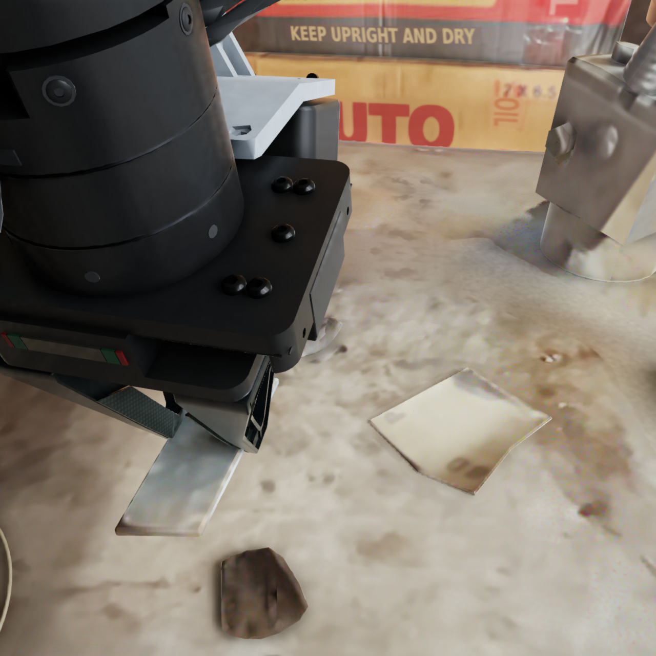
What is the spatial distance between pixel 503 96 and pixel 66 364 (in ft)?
2.893

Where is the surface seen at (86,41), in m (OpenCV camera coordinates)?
(-0.042, -0.050, 0.107)

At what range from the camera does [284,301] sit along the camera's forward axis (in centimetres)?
13.7

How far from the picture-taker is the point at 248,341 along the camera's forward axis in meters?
0.133

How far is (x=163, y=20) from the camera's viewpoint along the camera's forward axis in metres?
0.111

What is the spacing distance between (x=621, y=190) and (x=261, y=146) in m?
0.320

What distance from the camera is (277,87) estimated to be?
183 millimetres

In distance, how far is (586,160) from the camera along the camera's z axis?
0.427 metres

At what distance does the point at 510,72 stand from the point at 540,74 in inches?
1.63

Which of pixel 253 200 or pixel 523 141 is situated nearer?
pixel 253 200

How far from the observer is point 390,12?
91.1 centimetres

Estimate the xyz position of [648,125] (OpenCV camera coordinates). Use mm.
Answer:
(196, -124, 381)

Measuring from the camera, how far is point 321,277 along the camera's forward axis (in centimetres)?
15.0

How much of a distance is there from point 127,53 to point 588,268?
0.414 meters

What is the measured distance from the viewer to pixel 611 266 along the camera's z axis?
1.471 feet

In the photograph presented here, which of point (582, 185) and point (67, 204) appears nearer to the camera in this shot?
point (67, 204)

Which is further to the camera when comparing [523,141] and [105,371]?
[523,141]
